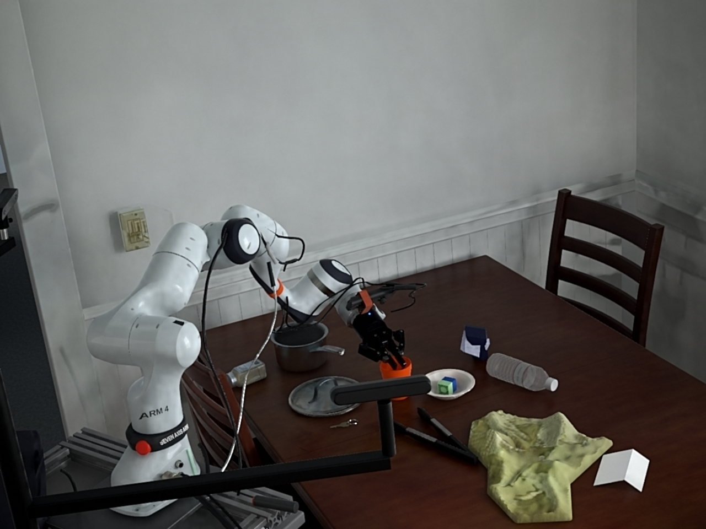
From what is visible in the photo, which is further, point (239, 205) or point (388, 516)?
point (239, 205)

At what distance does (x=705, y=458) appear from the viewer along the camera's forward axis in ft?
8.264

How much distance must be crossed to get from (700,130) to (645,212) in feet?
1.431

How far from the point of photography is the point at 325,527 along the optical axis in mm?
2562

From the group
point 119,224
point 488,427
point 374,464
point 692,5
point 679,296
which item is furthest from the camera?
point 679,296

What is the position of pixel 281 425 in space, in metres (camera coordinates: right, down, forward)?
(-0.175, 0.394, 2.817)

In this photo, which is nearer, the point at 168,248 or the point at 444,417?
the point at 168,248

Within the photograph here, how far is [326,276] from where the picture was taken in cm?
288.8

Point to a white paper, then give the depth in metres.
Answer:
[625, 469], 2.467 metres

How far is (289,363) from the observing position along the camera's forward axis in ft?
9.995

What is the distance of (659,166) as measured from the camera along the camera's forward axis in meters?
3.684

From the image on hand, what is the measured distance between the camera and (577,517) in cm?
236.9

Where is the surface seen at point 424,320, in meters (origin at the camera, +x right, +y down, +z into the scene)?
(0.205, 0.159, 3.272)

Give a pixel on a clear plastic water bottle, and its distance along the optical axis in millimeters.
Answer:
(517,376), 2848 millimeters

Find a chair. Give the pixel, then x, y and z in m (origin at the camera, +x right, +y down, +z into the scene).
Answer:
(610, 222), at (0.765, -0.125, 3.414)

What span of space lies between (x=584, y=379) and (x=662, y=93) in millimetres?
1143

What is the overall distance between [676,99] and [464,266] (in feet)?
2.707

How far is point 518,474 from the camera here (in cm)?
249.7

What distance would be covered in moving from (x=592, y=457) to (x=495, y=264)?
3.705 ft

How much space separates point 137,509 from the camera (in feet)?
7.975

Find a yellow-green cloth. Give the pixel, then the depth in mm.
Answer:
[521, 453], 2578 mm
